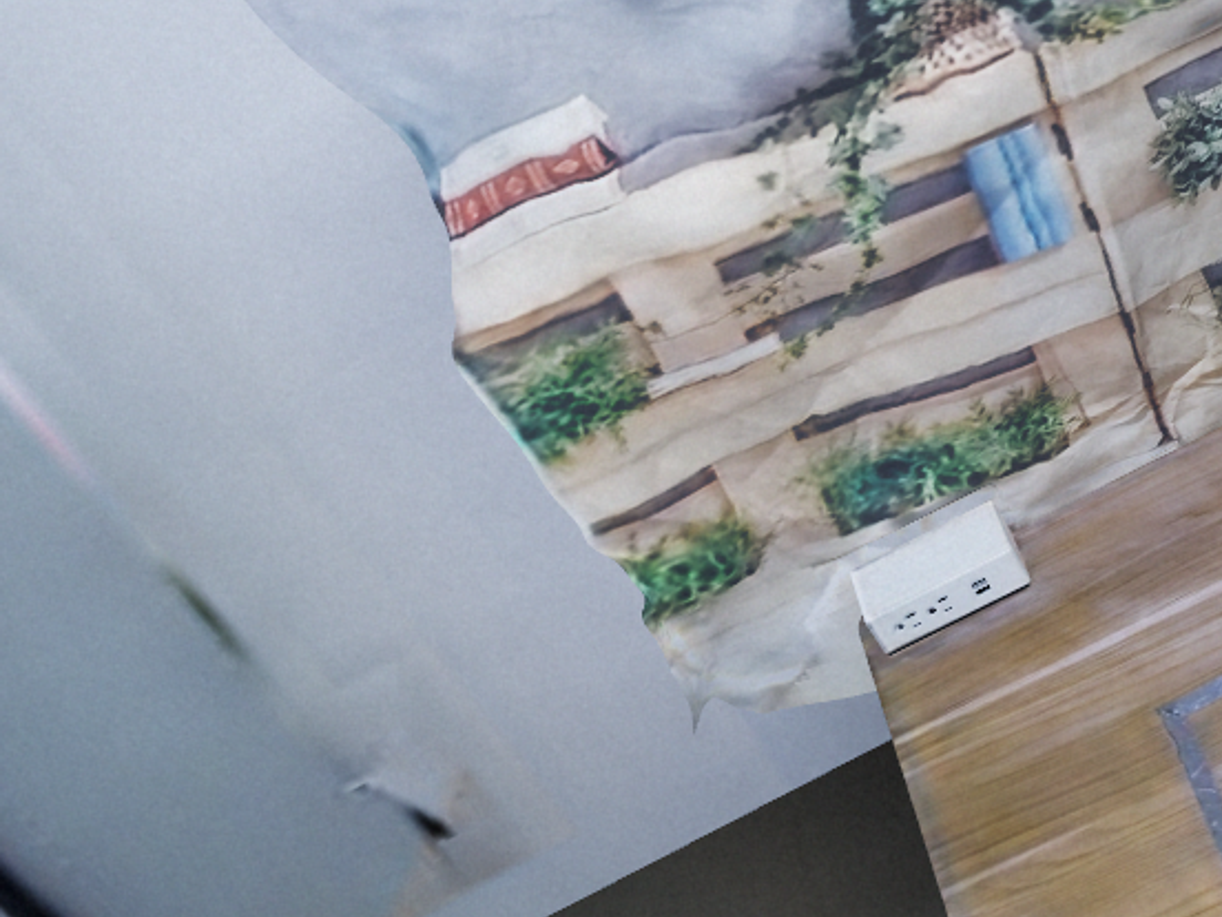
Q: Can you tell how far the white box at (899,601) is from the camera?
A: 2.20 m.
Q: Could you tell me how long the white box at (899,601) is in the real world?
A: 0.14 m.
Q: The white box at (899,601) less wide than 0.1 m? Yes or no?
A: Yes.
